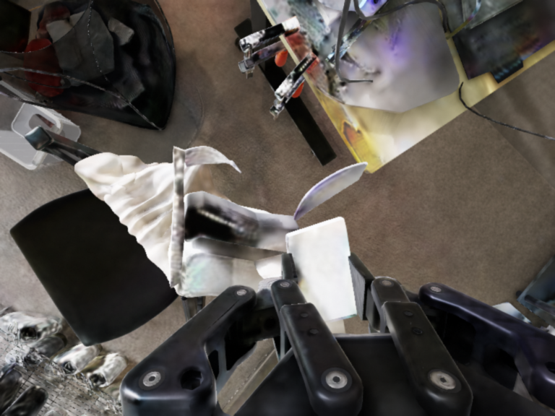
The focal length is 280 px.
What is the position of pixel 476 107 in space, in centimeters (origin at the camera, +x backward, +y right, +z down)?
(-130.9, 93.4, -47.3)

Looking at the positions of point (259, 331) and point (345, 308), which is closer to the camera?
point (259, 331)

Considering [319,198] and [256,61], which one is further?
[256,61]

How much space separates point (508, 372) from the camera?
0.100 meters

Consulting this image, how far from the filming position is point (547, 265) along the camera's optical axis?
140.9cm

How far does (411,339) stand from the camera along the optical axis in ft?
0.269

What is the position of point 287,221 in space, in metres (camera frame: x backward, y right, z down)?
(-0.266, 0.010, 0.013)

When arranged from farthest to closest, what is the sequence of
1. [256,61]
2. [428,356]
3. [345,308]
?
[256,61], [345,308], [428,356]

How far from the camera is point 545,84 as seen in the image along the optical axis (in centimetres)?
131.0

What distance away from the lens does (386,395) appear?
0.071 metres

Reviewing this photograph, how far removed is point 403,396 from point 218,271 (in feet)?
0.665

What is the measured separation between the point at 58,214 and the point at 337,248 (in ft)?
3.141

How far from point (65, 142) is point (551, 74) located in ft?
6.230

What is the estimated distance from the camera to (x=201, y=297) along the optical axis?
0.736 m

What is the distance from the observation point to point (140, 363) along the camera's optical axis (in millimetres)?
78

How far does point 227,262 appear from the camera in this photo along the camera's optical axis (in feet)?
0.821

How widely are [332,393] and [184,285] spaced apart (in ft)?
0.715

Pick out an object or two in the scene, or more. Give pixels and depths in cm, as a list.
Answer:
- running shoe [19, 323]: 127.4 cm
